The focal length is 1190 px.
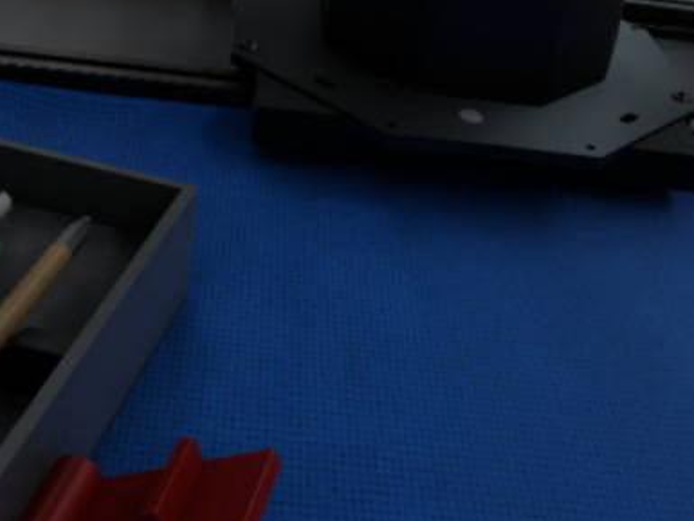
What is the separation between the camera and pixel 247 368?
367 millimetres

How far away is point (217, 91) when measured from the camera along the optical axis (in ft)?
1.595

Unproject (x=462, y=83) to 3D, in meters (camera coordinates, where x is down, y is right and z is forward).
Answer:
(-0.071, 0.047, 0.477)

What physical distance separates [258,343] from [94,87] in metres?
0.160

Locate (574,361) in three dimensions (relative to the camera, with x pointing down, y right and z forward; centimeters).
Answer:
(3.3, 7.5, 39.7)

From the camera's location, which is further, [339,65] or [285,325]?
[339,65]

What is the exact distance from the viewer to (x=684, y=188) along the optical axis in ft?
1.592

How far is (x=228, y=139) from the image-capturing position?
1.564 ft

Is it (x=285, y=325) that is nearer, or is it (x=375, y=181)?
(x=285, y=325)

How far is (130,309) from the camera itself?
1.060 feet

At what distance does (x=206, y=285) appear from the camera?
40.0 centimetres

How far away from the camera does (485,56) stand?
0.471 meters

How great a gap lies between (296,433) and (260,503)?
85mm

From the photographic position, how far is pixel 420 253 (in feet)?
1.437

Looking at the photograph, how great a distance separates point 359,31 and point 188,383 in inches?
7.58

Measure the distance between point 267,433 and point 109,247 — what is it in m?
0.077

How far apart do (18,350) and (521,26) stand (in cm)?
25.3

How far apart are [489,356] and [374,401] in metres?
0.049

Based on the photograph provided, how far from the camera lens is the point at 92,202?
372mm

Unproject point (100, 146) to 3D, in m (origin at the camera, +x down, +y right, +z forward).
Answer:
(-0.044, -0.096, 0.461)
